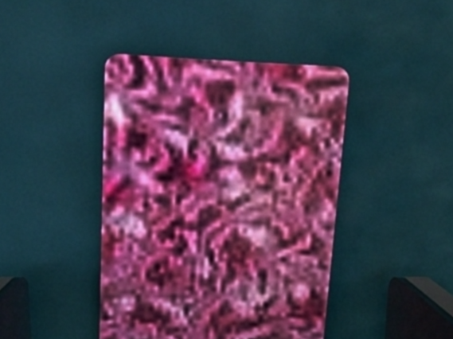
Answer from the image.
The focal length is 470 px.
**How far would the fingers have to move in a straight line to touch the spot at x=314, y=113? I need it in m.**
about 0.05m

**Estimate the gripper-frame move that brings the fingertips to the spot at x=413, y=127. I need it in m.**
right by 0.05m / up by 0.04m / forward by 0.01m

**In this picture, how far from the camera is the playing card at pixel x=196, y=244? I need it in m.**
about 0.12m

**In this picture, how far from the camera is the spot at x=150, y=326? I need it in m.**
about 0.12m

